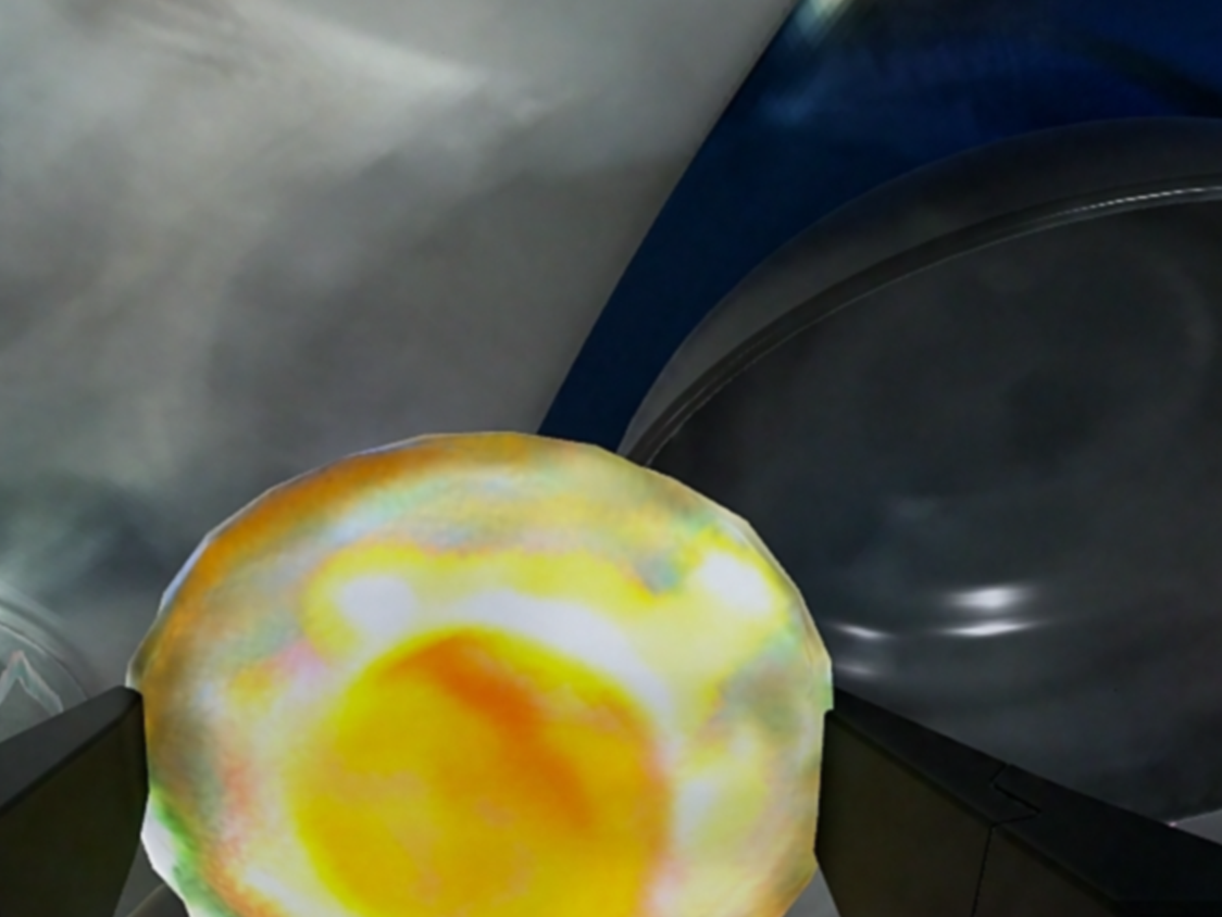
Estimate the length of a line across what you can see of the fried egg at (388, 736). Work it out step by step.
Actual span ≈ 7.8 cm
Edge pixels: (144, 713), (820, 777)
Apparent span = √((820 − 144)² + (777 − 713)²) = 679 px
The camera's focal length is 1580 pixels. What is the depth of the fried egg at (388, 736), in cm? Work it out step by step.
Depth = focal length × actual span ÷ apparent span = 1580 × 7.8 ÷ 679 = 18.2 cm
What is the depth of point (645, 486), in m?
0.168
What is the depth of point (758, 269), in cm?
28.4
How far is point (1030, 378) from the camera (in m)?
0.347
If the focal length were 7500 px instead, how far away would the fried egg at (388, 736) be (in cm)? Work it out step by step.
Depth = focal length × actual span ÷ apparent span = 7500 × 7.8 ÷ 679 = 86.2 cm
